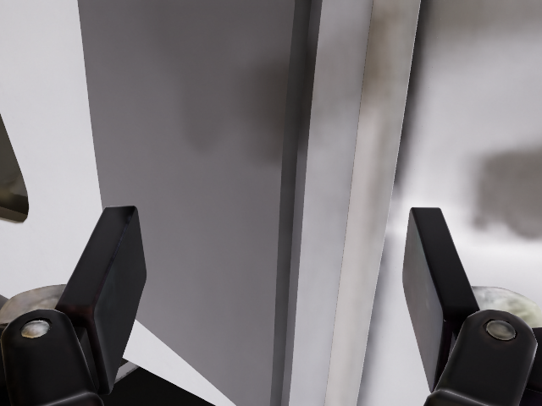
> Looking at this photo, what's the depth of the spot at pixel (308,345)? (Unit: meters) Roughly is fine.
0.19 m.
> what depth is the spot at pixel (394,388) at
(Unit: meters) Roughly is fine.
0.20 m.
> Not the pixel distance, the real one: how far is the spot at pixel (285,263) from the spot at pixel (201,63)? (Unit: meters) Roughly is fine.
0.05 m.
